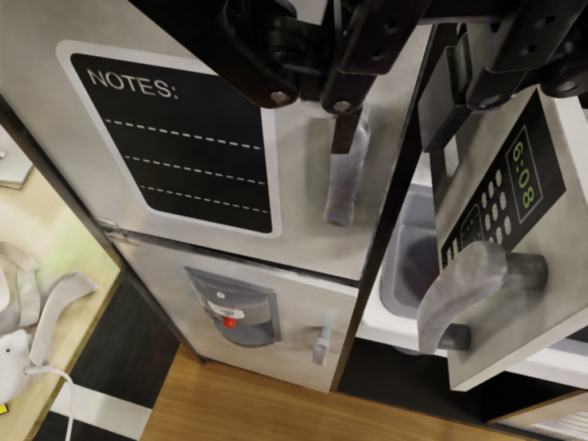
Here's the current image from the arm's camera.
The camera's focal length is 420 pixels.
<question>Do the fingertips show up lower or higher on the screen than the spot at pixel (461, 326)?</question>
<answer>Higher</answer>
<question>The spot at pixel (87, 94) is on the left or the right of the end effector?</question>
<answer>Left</answer>
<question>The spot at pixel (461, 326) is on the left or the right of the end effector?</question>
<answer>Right</answer>
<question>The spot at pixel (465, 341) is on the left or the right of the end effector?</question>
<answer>Right</answer>
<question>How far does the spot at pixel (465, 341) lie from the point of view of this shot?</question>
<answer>0.212 m</answer>
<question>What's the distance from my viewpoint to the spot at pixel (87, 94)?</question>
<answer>0.275 m</answer>
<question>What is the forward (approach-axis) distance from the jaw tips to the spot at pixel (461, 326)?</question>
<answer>0.070 m</answer>
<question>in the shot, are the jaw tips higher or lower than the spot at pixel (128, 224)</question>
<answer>Higher</answer>
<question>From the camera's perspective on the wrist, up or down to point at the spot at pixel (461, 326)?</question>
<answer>Down</answer>
